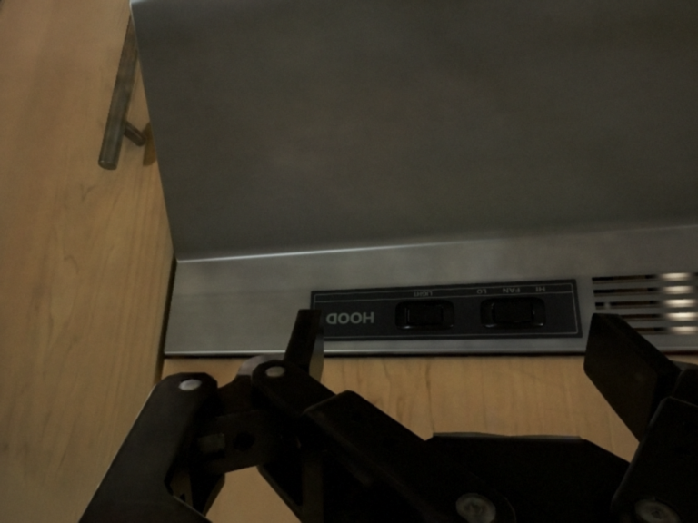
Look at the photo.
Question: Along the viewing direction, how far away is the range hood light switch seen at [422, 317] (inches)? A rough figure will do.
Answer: Around 10in.

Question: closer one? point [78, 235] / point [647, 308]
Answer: Point [647, 308].

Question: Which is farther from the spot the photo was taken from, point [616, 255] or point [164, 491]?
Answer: Point [616, 255].

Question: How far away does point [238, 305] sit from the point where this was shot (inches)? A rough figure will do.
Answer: Around 12in.

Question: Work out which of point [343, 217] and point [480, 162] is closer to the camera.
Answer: Point [480, 162].

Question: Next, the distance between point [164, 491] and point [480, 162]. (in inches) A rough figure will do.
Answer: Around 8in.

